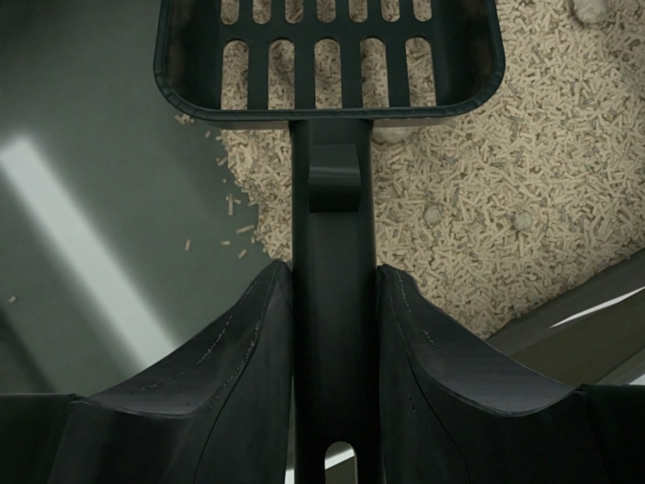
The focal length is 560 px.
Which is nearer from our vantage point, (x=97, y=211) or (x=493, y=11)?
(x=493, y=11)

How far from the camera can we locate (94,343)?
230mm

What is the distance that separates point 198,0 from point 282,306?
0.408 ft

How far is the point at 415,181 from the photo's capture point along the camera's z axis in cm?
23.4

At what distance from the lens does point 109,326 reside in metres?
0.231

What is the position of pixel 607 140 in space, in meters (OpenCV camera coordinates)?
(0.119, -0.042, 0.234)

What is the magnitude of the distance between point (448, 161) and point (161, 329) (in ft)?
0.450

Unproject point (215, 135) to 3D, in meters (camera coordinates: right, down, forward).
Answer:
(-0.045, -0.045, 0.237)

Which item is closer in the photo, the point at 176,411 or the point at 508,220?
the point at 176,411

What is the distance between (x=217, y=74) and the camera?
0.636 feet

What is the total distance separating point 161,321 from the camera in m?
0.233

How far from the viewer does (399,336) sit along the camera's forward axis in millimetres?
93

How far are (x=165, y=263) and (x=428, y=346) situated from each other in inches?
6.63

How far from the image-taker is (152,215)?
234 mm

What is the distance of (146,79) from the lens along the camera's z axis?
0.235 metres

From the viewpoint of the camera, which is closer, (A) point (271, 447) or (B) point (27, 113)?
(A) point (271, 447)

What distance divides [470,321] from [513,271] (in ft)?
0.090
